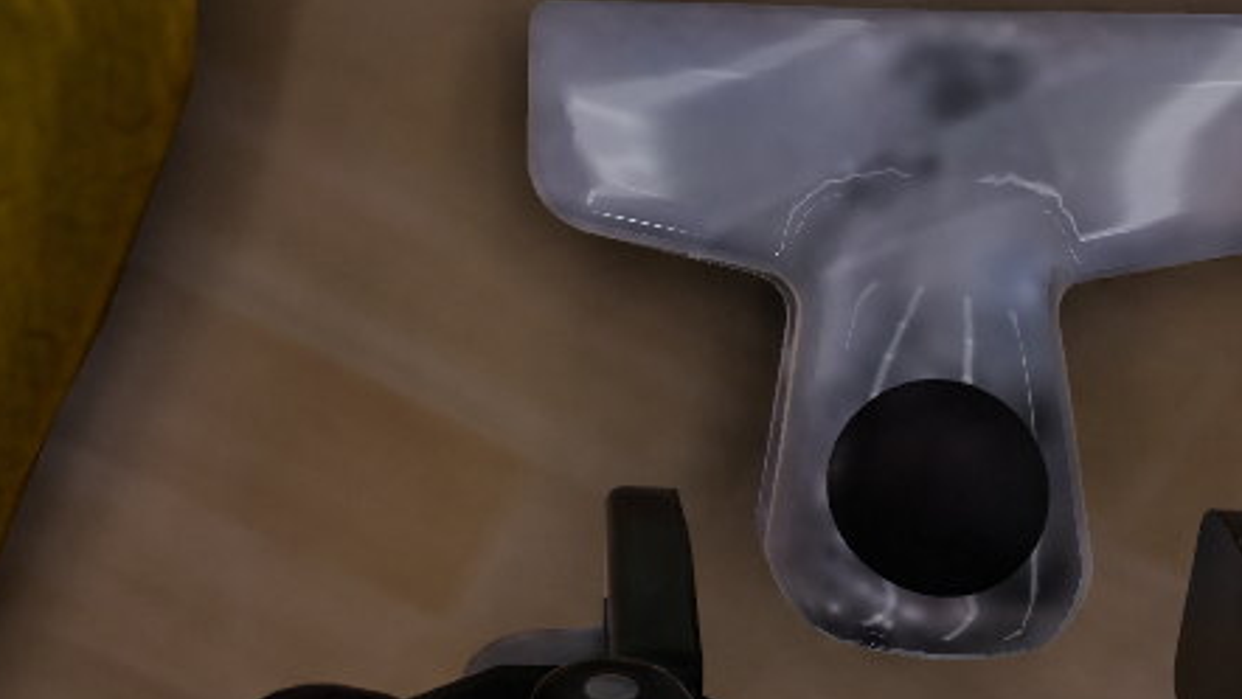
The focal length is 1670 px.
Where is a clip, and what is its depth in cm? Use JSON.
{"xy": [909, 122], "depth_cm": 17.8}
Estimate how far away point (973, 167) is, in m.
0.18
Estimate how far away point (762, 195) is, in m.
0.18
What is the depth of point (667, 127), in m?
0.18
